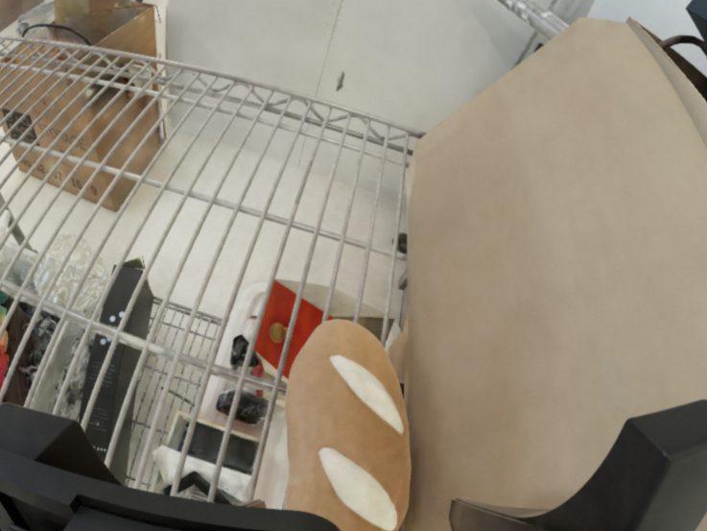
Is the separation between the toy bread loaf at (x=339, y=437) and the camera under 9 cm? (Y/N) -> N
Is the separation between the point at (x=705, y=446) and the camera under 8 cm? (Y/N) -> Y
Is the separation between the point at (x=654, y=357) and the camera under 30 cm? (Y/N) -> Y
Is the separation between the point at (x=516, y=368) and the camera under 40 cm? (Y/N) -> Y
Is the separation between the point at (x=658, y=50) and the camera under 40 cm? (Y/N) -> Y
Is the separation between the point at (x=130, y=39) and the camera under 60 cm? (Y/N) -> N
